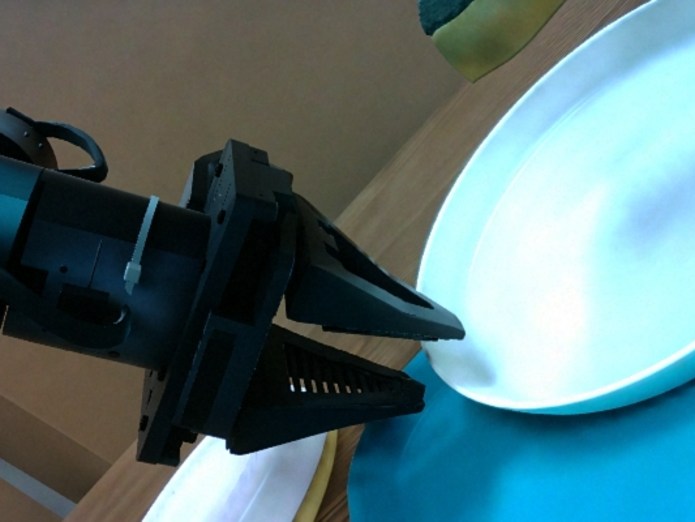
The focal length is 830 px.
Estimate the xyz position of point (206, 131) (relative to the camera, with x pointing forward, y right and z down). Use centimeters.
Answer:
(72.4, -12.4, -11.4)

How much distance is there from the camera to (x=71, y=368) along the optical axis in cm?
84.7

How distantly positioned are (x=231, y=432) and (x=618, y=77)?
0.222 meters

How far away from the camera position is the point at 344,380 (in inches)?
12.67

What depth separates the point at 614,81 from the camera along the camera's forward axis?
361mm

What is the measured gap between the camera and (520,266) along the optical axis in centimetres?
33.8

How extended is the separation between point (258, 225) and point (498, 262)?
0.135 meters

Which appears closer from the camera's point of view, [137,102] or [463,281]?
[463,281]

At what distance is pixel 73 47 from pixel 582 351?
55.8 cm

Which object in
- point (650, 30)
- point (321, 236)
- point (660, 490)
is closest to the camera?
point (660, 490)

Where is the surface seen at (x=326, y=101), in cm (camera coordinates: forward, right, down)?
(71.2, -1.8, -13.7)

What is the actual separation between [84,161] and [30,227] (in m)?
0.510

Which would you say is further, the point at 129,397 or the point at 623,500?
the point at 129,397

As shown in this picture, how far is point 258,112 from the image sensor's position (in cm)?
71.6

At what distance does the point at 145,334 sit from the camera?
26.1 centimetres

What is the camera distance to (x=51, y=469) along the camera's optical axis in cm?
92.0

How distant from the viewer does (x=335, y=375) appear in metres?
0.316
